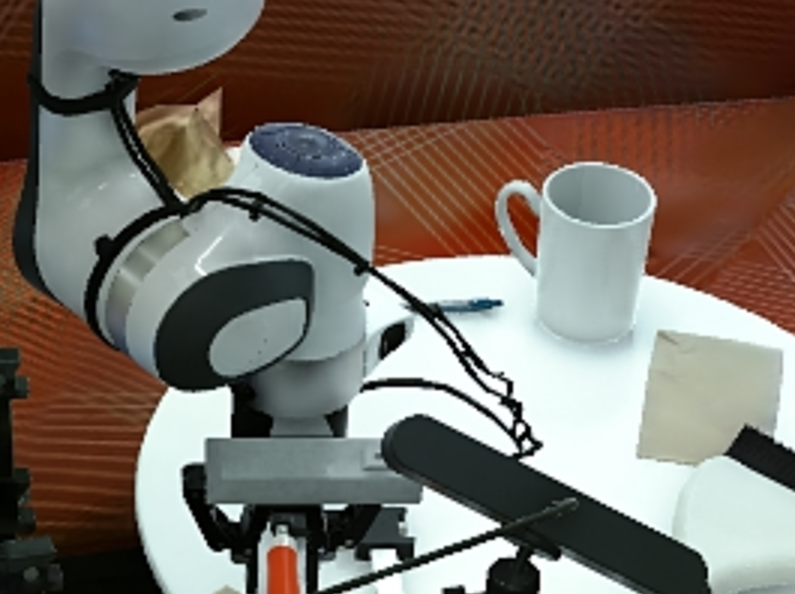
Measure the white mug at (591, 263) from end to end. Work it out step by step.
Real size ~ 14.4 cm
Edges: (565, 168), (613, 341)
Size in pixels = sqrt((613 - 565)**2 + (341 - 168)**2) = 180 px
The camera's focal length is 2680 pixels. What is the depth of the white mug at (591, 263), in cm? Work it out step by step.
Depth = focal length * real size / size in pixels = 2680 * 14.4 / 180 = 214.4 cm
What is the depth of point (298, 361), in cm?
164.6
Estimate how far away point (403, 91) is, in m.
2.914
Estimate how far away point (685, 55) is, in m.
3.009
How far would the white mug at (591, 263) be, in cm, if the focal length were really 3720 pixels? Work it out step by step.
Depth = focal length * real size / size in pixels = 3720 * 14.4 / 180 = 297.6 cm
